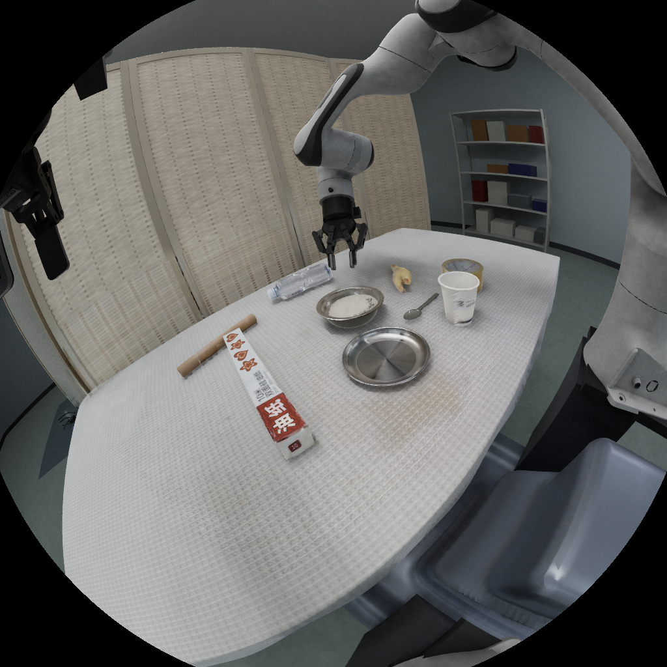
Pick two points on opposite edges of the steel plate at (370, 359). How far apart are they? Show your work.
Real size ≈ 14.0 cm
Opposite edges: (342, 356), (429, 356)
Size in pixels = 429 - 342 = 87 px
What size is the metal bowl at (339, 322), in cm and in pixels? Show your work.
Real size ≈ 12.8 cm
Opposite edges: (318, 313), (383, 300)
Size in pixels = √((383 - 318)² + (313 - 300)²) = 66 px
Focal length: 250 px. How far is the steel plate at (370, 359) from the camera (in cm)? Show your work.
Depth = focal length · real size / size in pixels = 250 · 14.0 / 87 = 40.2 cm
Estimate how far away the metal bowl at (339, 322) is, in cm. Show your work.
Depth = focal length · real size / size in pixels = 250 · 12.8 / 66 = 48.5 cm
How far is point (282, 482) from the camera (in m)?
0.256
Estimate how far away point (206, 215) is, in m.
0.673
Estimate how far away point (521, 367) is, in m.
0.302
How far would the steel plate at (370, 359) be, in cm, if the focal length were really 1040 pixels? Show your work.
Depth = focal length · real size / size in pixels = 1040 · 14.0 / 87 = 167.4 cm
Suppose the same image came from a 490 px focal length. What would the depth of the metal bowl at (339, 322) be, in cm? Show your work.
Depth = focal length · real size / size in pixels = 490 · 12.8 / 66 = 95.0 cm
